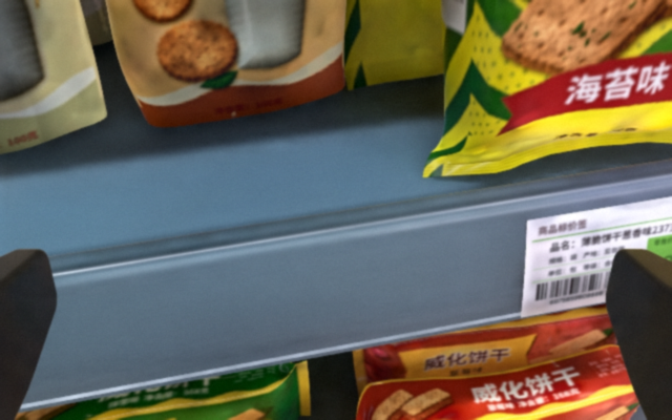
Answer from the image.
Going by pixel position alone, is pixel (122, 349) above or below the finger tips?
In the photo, pixel (122, 349) is below the finger tips.
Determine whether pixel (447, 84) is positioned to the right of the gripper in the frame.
yep
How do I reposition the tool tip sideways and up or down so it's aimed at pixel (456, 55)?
The offset is 3.8 cm right and 0.4 cm up.
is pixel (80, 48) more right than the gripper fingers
nope
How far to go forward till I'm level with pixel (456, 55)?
12.0 cm along the approach axis.
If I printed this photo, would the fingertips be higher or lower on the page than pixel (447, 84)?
The fingertips are lower in the photo.
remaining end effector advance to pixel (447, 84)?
12.6 cm or so.
